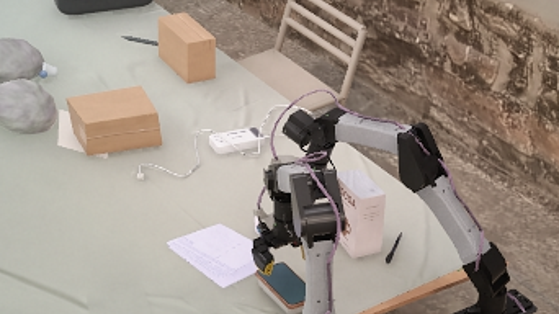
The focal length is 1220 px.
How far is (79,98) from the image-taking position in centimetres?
341.1

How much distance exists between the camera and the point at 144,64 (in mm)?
3873

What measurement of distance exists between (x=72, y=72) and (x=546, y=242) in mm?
1563

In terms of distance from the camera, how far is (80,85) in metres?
3.736

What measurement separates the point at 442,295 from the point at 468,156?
2.398ft

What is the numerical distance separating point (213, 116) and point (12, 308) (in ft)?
3.324

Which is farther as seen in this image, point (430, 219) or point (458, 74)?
point (458, 74)

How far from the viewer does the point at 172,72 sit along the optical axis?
12.553 ft

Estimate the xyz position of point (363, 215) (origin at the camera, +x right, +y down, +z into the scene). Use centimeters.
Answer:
(20.0, 13.8, 289.3)

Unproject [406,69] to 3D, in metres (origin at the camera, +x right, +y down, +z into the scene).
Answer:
(0.453, -0.313, 4.358)

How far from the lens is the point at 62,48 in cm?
397.1

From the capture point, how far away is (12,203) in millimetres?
3148

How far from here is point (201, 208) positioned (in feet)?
10.283

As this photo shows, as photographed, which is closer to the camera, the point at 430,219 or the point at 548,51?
the point at 430,219

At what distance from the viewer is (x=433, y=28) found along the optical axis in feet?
13.742

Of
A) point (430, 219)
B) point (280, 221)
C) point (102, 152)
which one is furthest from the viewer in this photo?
point (102, 152)

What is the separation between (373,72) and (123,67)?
1088 mm

